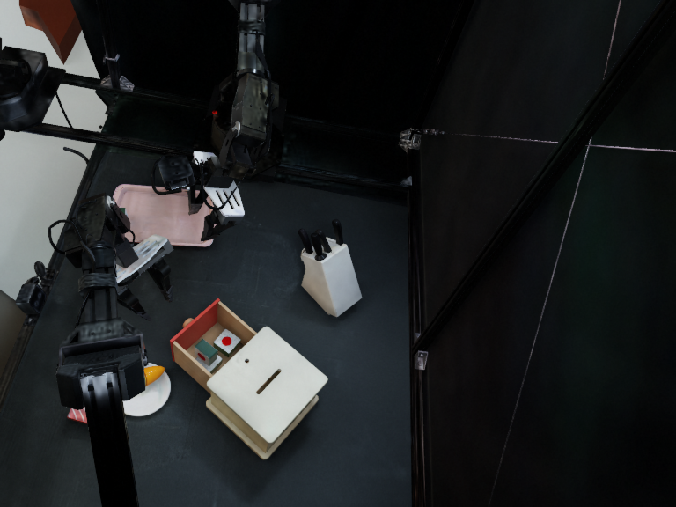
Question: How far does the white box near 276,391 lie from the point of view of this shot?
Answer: About 0.985m.

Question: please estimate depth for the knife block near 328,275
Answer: About 1.130m.

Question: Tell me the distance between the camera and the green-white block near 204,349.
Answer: About 1.036m.

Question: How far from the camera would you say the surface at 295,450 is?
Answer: About 1.046m.

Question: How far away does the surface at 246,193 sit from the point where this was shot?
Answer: About 1.336m.

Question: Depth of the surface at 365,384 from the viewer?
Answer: About 1.138m.

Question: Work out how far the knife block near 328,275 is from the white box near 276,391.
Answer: About 0.254m.

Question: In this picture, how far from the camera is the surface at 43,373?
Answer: About 1.037m.

